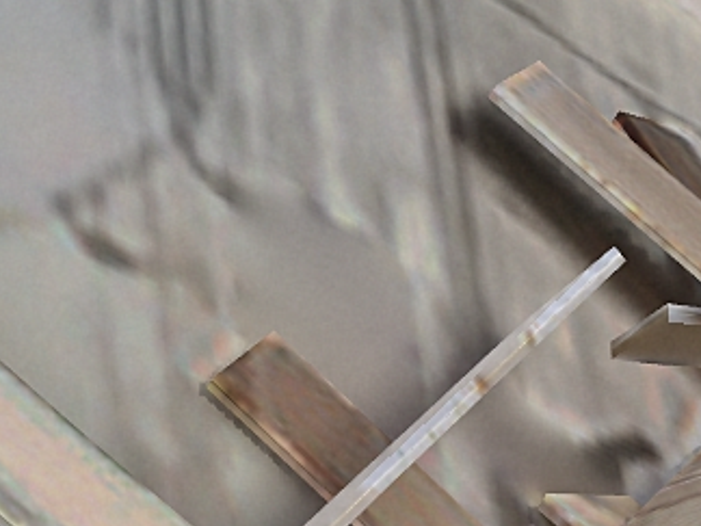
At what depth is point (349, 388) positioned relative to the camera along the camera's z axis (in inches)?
20.06

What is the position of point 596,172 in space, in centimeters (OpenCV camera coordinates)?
(2.5, -0.9, 55.1)

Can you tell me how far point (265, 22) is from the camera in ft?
1.804

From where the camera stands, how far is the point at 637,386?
54.2 cm

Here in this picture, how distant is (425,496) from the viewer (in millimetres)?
499

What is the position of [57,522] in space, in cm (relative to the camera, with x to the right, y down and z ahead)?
(-2.5, 2.2, 46.1)

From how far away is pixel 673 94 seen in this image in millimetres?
593

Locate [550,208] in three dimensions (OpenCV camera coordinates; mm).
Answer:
(21, -6, 558)

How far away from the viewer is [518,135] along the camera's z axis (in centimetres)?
56.5

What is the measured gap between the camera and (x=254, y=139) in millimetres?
532

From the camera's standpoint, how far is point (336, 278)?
52.2 cm

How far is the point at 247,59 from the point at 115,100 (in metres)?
0.025

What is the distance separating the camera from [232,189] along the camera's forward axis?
52.3cm
